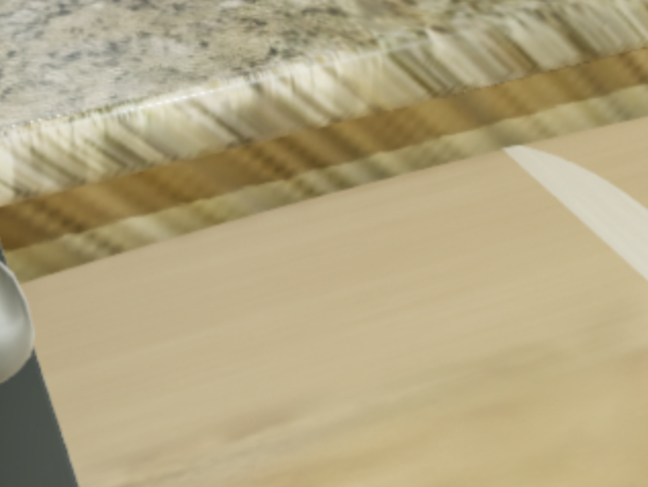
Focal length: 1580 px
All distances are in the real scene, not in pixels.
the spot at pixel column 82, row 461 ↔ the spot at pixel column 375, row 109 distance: 0.21 m.
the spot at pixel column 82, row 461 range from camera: 0.60 m.
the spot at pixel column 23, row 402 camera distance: 0.42 m.
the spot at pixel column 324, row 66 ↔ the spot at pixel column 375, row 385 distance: 0.14 m.
